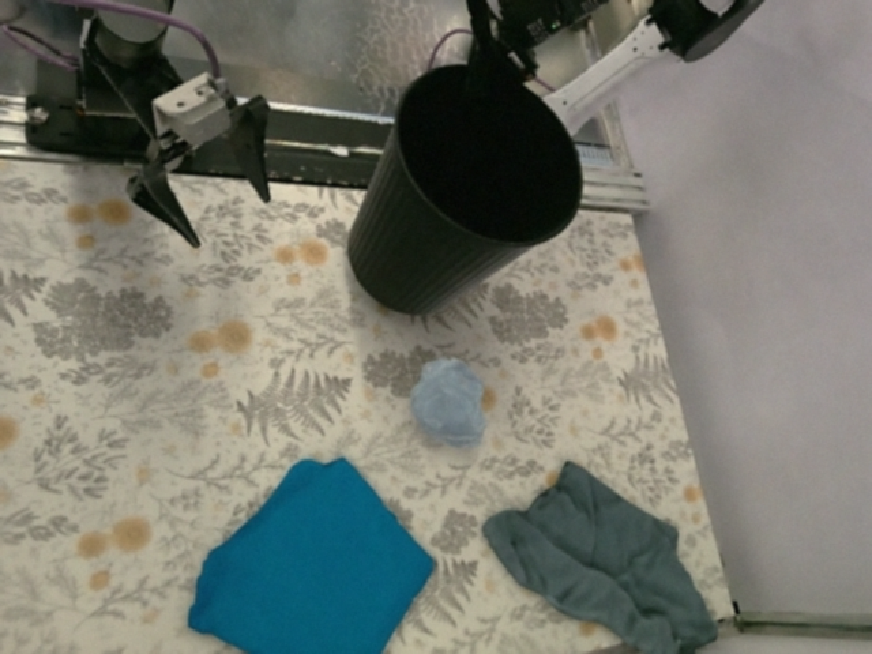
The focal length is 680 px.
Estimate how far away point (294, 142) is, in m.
1.02
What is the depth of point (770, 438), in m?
1.07
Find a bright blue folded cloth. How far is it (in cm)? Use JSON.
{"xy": [289, 555], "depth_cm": 81.1}
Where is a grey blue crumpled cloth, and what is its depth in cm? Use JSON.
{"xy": [557, 557], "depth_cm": 95.0}
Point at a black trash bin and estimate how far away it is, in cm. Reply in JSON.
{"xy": [453, 179], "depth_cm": 97.6}
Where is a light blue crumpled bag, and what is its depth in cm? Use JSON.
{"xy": [453, 394], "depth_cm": 89.6}
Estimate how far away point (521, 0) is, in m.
0.73
